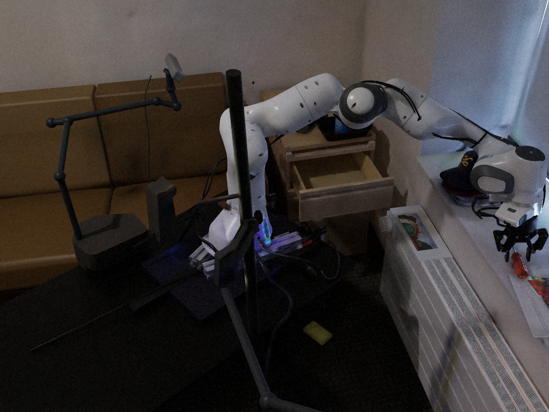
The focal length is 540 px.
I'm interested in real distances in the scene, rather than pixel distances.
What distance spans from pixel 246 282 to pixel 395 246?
92.2 centimetres

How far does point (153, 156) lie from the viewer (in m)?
2.548

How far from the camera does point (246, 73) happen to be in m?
2.586

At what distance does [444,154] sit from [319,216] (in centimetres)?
54.1

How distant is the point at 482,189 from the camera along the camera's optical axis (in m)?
1.415

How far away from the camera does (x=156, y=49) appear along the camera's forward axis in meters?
2.447

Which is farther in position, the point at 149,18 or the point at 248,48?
the point at 248,48

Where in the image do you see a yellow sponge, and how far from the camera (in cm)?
[313,331], 235.7 cm

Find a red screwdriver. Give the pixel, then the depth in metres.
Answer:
(524, 273), 1.518 metres

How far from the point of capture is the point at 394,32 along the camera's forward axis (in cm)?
216.0

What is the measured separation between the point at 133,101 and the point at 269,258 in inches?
46.21

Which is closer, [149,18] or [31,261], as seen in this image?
[31,261]

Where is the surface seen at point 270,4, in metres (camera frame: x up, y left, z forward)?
(0.900, 0.018, 2.410)

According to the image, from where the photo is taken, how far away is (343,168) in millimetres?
2425

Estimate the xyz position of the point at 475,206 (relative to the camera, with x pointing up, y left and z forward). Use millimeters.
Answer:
(-1, -674, 1804)

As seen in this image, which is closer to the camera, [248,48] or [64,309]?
[64,309]

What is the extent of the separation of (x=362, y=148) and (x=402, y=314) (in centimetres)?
69.9

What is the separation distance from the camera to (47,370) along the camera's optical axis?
1373 mm

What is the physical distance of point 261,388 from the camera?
98.2cm
